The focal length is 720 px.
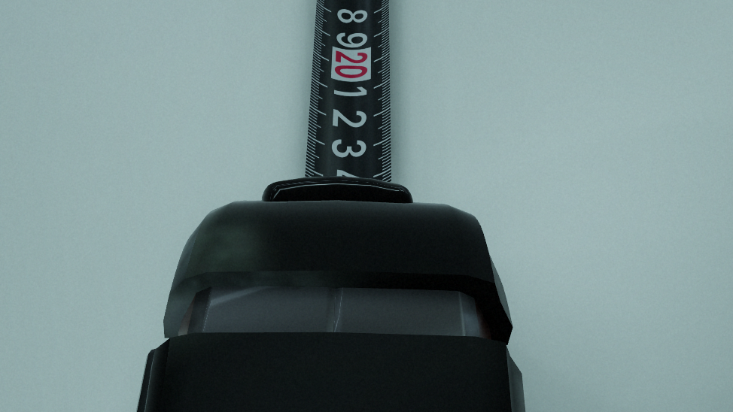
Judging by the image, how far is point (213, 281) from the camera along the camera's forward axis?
0.084m

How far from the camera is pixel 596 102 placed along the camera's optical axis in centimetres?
21.0

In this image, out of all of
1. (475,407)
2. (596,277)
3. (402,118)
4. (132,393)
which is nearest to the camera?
(475,407)

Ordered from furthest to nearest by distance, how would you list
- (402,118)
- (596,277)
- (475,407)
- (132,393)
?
(402,118) > (596,277) > (132,393) > (475,407)

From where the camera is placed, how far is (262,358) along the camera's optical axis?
7.4 cm

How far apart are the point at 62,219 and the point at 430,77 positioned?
0.109 metres

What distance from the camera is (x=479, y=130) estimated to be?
0.203 m

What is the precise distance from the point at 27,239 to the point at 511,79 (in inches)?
5.48

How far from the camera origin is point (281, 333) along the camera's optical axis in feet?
0.249

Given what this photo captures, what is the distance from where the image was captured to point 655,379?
16.4 centimetres

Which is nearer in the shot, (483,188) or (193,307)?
(193,307)

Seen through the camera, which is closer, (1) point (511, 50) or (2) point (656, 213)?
(2) point (656, 213)

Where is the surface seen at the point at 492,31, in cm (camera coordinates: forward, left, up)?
(22.5, -3.9, 5.4)

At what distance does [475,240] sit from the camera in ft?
0.295

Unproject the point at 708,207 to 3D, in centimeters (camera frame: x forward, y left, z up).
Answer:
(19.1, -9.0, 0.0)

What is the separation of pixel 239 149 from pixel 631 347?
11.1cm

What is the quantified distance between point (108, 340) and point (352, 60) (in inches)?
3.95

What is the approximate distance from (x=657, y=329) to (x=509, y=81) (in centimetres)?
8.3

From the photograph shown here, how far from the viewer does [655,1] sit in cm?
23.5

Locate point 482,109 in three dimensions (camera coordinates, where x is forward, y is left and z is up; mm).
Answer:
(207, -33, 28)

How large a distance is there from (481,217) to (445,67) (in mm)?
53

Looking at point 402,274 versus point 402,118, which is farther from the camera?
point 402,118

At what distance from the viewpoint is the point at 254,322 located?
8.0 centimetres
